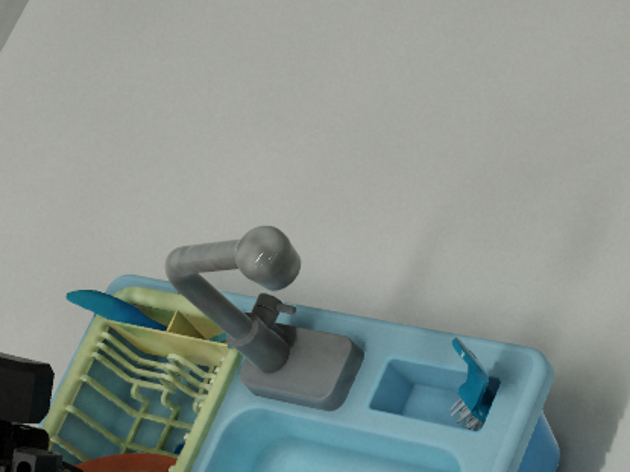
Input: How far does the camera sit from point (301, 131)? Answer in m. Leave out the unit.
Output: 1.76
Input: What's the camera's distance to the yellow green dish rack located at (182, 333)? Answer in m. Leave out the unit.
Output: 1.59
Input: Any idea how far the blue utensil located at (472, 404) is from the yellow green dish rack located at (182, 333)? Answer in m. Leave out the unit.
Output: 0.27
